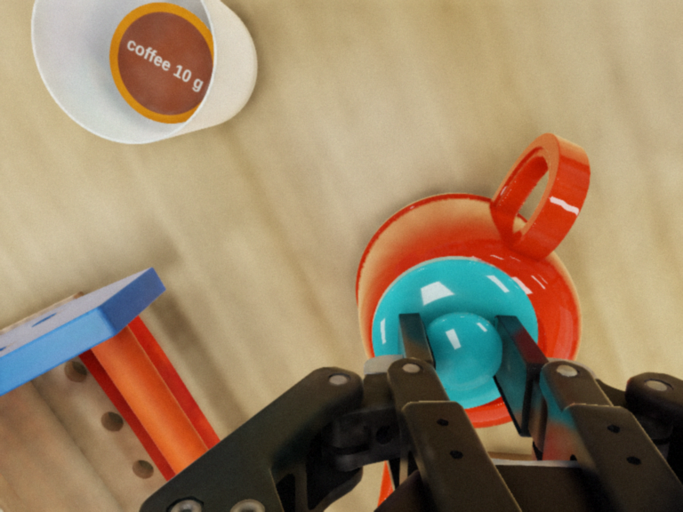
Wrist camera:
Would you say the spot at (68, 231) lies more than 0.1 metres from where the camera is? Yes
I'd like to know which is nearer the camera: the spot at (543, 276) or the spot at (220, 263). spot at (543, 276)
What's the 3D distance the spot at (543, 276) to the spot at (220, 263)? (in meters) 0.182
